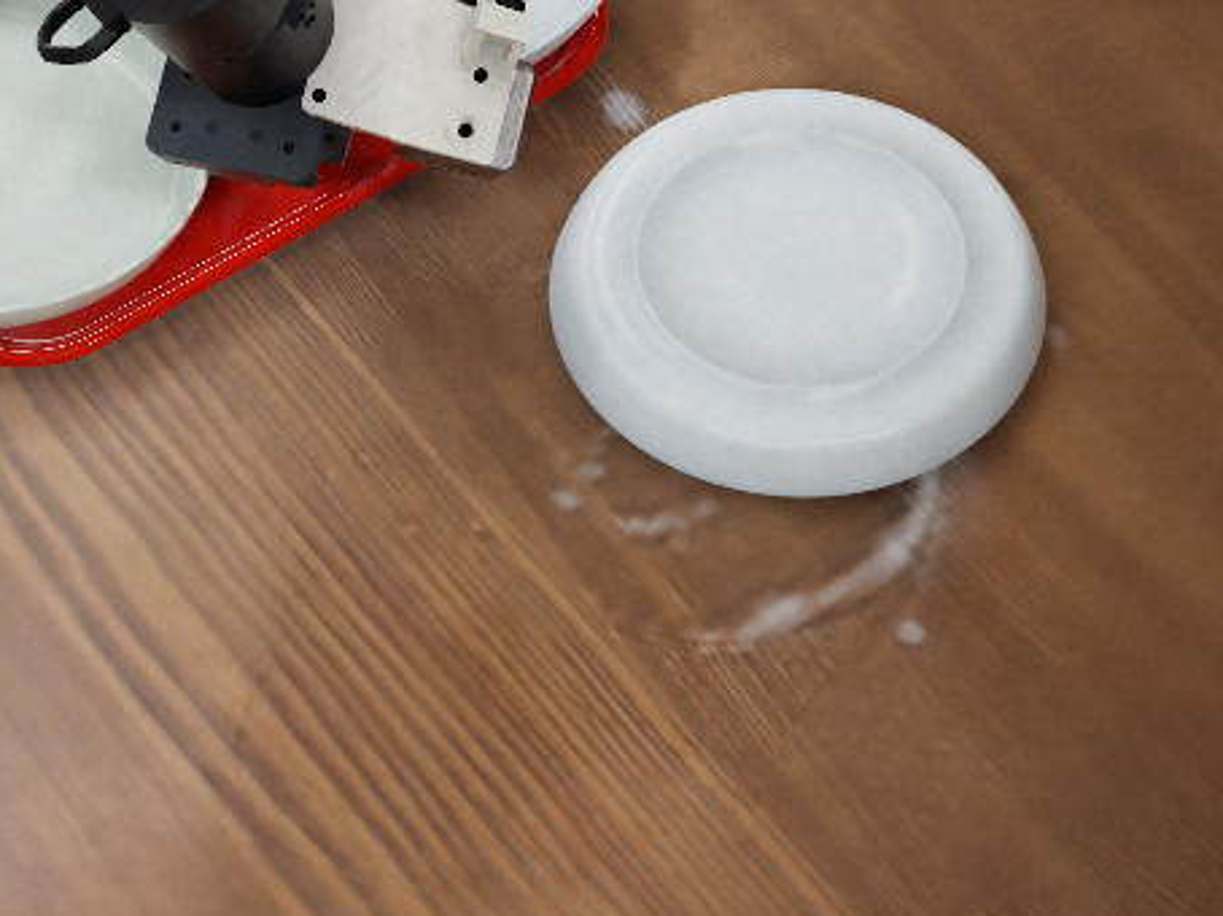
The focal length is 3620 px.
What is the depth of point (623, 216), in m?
1.339
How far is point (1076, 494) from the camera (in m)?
1.293
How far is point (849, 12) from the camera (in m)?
1.424
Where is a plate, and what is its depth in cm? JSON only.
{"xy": [672, 289], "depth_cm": 132.0}
